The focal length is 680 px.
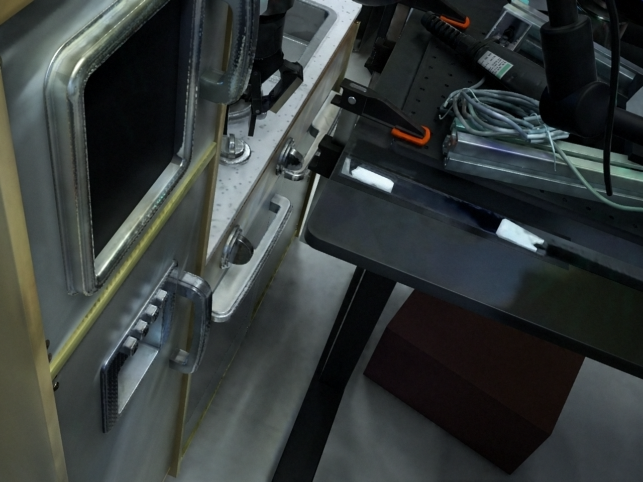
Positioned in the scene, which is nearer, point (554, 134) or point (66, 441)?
point (66, 441)

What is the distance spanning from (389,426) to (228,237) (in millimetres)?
642

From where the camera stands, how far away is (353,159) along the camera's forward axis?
2.253 feet

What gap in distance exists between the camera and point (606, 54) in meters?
0.85

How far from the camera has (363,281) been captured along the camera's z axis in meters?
1.03

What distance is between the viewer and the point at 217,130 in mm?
590

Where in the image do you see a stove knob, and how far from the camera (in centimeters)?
[236,147], 85.6 centimeters

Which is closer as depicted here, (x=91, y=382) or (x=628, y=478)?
(x=91, y=382)

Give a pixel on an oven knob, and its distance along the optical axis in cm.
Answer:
[238,248], 82.4 cm

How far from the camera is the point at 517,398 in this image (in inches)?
46.67

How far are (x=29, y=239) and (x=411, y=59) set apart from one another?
59.8cm

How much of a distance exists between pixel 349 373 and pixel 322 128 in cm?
42.7

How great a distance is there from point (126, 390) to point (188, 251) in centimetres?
14.5

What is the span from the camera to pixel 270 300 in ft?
4.68

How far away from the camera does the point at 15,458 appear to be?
0.52 meters

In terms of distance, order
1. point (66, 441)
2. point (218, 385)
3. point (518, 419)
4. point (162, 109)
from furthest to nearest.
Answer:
1. point (218, 385)
2. point (518, 419)
3. point (66, 441)
4. point (162, 109)

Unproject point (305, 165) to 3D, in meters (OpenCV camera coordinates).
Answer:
(-0.025, -0.118, 1.073)

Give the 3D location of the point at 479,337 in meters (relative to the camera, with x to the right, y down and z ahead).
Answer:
(0.291, 0.178, 1.257)

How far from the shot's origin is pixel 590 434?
1.37 m
